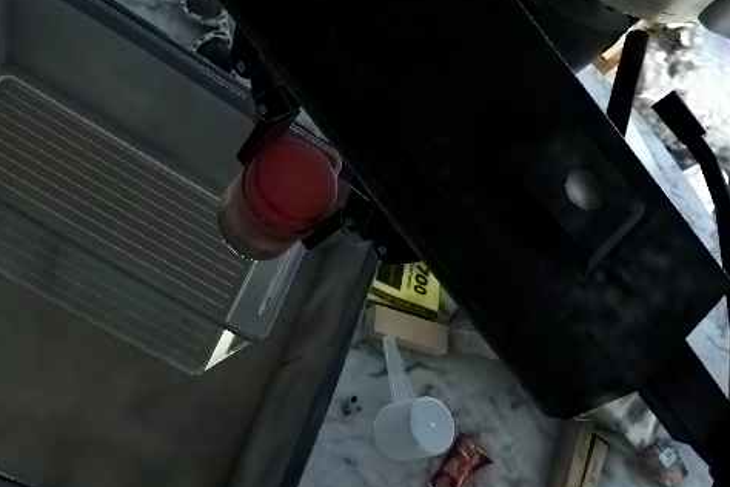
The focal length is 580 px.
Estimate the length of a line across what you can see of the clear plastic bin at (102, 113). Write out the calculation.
Actual size: about 18.5 cm
Edges: (3, 275), (155, 36)
Apparent size = sqrt((155 - 3)^2 + (275 - 36)^2) = 283 px
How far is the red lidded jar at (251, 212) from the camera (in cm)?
29.7
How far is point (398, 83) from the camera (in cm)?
9.7
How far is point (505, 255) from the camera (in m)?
0.099
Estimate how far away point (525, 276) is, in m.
0.099
